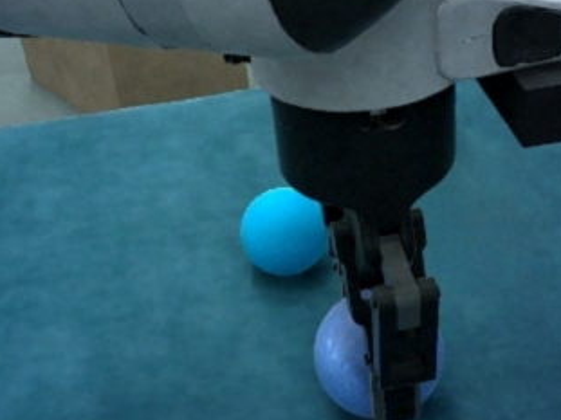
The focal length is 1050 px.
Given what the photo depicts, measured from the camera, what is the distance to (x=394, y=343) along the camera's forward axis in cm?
41.6

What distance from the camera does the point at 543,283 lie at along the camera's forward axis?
0.580 metres

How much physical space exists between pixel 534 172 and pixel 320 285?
0.173 m

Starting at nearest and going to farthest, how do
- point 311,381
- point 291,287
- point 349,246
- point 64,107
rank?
1. point 349,246
2. point 311,381
3. point 291,287
4. point 64,107

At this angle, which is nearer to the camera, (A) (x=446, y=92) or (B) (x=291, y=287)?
(A) (x=446, y=92)

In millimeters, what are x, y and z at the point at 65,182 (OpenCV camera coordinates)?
(-147, -18, 721)

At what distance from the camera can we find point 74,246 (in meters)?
0.658

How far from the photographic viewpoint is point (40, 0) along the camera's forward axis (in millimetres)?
294

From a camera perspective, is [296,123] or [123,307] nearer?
[296,123]

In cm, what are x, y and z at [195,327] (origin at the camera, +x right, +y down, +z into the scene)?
(-4.7, 6.5, 58.1)

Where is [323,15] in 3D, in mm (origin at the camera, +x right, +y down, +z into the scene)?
(11, -50, 271)

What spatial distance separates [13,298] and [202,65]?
65.07 inches

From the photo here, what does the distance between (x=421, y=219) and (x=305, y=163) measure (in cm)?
6.3

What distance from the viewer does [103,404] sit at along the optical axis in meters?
0.538

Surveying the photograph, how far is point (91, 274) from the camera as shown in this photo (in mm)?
631

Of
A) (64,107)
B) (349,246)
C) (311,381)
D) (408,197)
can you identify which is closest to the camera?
(408,197)

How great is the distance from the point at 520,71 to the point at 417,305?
9.8 centimetres

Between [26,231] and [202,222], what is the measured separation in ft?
0.377

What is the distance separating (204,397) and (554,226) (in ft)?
0.779

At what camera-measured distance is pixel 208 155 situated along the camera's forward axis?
732 mm

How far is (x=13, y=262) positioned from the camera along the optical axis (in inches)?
25.61

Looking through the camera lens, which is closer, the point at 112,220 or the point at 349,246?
the point at 349,246

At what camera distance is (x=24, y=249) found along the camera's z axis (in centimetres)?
66.1
